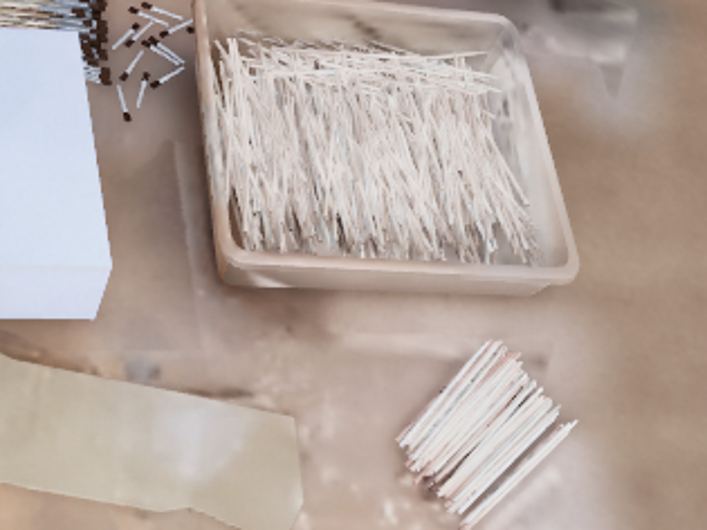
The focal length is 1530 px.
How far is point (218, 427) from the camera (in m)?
1.218
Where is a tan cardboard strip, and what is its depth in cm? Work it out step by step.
Position in the image: (151, 439)
Endpoints: (67, 496), (93, 375)
Size in the image = sqrt((93 - 67)^2 + (496 - 375)^2) = 124 px
True size: about 10.2 cm
Distance = focal length * true size / size in the image = 1530 * 10.2 / 124 = 125.9 cm
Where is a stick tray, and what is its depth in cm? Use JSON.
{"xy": [304, 156], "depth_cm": 137.3}
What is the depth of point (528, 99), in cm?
141.9
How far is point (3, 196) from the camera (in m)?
1.193
